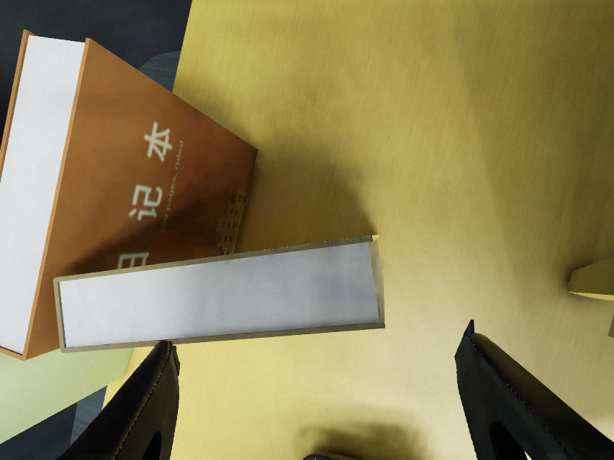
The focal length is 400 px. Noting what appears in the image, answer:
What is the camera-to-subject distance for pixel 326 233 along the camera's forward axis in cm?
43.9

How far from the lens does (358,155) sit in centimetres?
43.4

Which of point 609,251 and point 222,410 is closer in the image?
point 609,251

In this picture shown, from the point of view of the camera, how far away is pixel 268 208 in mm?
452

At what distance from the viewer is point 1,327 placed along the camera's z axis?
0.202 m

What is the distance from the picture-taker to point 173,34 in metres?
1.161

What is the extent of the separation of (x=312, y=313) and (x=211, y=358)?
33.3 centimetres

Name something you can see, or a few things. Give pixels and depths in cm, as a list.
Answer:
- book [206, 302]: 18.2 cm

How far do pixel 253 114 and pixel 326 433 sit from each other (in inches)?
14.35

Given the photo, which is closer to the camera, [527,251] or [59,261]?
[59,261]

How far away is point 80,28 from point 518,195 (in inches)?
42.27

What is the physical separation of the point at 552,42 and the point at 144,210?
40.8 centimetres

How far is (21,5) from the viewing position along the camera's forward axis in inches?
31.24

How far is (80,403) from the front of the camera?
135.3 cm

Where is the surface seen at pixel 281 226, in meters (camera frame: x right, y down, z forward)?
(-0.029, -0.004, 0.449)

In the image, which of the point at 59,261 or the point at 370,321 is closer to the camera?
the point at 370,321

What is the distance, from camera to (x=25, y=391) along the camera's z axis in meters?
0.332

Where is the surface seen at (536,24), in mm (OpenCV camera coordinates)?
(223, -201, 403)
